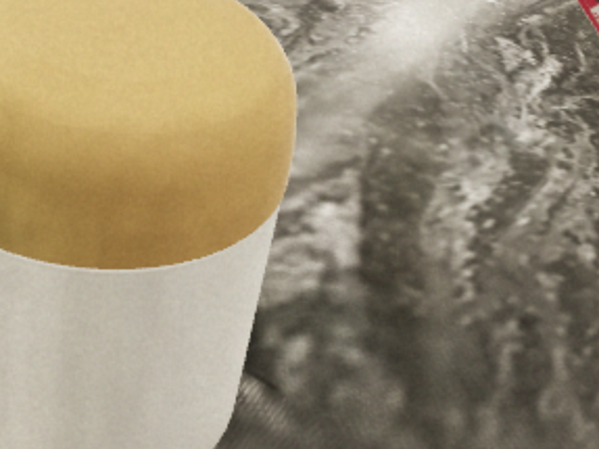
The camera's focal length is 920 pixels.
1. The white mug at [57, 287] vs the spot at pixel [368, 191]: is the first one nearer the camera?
Yes
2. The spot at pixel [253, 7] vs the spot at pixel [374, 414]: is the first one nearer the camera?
No
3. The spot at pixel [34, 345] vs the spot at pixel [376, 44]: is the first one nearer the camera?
Yes
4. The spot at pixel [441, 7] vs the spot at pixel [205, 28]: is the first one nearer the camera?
No
